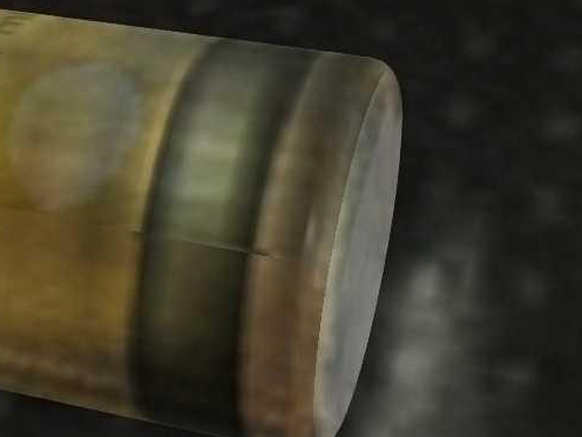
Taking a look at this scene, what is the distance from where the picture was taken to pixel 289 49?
10.70 inches

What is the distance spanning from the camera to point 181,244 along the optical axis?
0.801 ft

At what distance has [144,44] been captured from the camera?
0.879 ft

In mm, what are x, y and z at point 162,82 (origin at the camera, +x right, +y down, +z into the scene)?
(-23, -24, 257)

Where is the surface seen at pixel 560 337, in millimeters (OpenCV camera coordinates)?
(57, 25, 311)

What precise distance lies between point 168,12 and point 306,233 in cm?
16.6

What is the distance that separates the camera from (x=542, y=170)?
1.141ft

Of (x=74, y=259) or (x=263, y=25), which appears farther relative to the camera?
(x=263, y=25)

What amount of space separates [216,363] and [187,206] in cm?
2.7

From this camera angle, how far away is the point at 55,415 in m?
0.30

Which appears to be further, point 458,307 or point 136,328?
point 458,307

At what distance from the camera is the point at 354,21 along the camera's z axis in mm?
390

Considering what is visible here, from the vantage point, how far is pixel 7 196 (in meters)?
0.25

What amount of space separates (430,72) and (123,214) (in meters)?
0.15

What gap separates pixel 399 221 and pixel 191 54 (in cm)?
8.8

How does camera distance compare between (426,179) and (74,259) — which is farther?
(426,179)

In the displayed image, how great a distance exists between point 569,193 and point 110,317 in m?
0.14

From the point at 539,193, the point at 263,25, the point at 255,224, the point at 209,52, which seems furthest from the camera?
the point at 263,25

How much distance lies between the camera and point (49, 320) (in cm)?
25.3

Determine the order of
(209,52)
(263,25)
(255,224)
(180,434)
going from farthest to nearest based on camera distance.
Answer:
(263,25)
(180,434)
(209,52)
(255,224)

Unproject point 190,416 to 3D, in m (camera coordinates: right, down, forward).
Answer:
(-0.018, 0.035, 0.260)

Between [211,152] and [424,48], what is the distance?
14.6 cm

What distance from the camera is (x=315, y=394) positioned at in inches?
9.75
